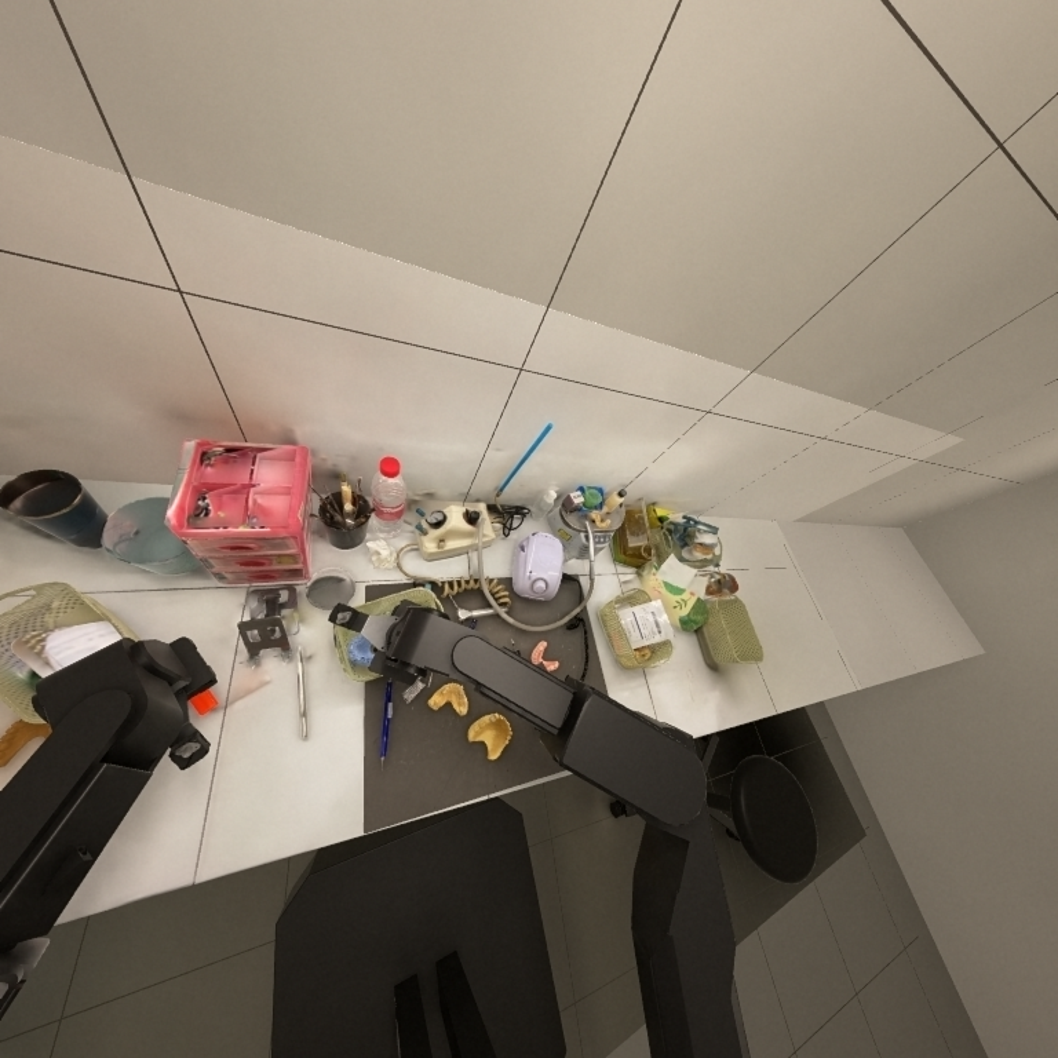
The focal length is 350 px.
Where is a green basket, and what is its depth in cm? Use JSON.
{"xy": [734, 621], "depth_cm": 97.7}
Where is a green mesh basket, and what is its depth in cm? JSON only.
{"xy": [608, 621], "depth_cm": 82.1}
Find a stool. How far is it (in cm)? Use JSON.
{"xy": [769, 795], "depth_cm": 110.9}
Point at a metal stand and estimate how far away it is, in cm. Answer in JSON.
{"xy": [266, 623], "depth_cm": 56.0}
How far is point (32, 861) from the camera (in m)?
0.242
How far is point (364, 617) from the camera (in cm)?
46.9
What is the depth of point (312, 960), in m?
0.773
